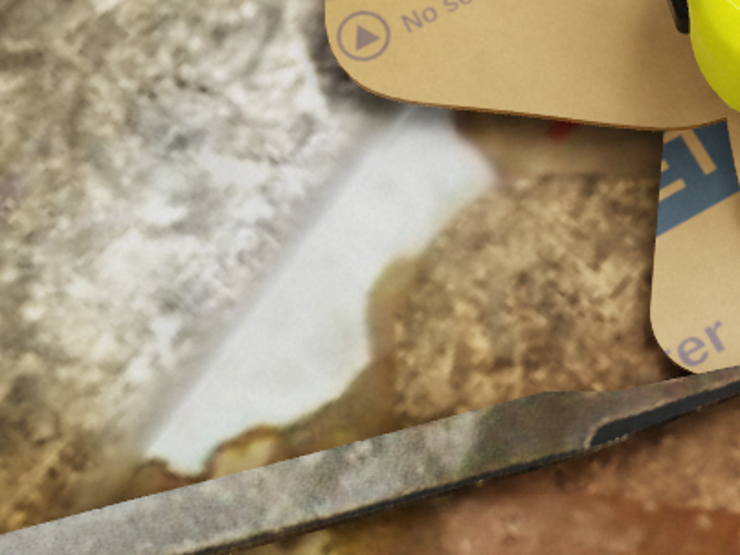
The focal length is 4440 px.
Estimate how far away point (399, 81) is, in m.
1.223
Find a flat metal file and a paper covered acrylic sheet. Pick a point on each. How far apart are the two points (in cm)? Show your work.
Flat metal file: pixel (388, 475), depth ≈ 118.4 cm
Paper covered acrylic sheet: pixel (718, 313), depth ≈ 119.7 cm
Gap across the image ≈ 9.9 cm
Depth gap = 119.7 - 118.4 = 1.3 cm
Distance = √(gap across the image² + depth gap²) = √(9.9² + 1.3²) = 10.0 cm
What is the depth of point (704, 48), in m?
1.189
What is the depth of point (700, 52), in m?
1.197
